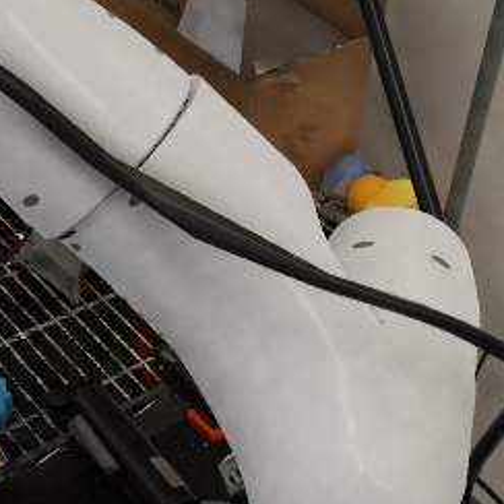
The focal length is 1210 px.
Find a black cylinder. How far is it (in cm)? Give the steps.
Pixel: (127, 465)
Opposite edges: (124, 488), (162, 457)
Size in the image = sqrt((162 - 124)^2 + (488 - 457)^2) = 49 px
Actual size ≈ 4.1 cm
Distance = focal length * actual size / size in the image = 1210 * 4.1 / 49 = 101.2 cm
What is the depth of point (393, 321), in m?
0.632
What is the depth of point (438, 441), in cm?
59.0
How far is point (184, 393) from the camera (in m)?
1.141
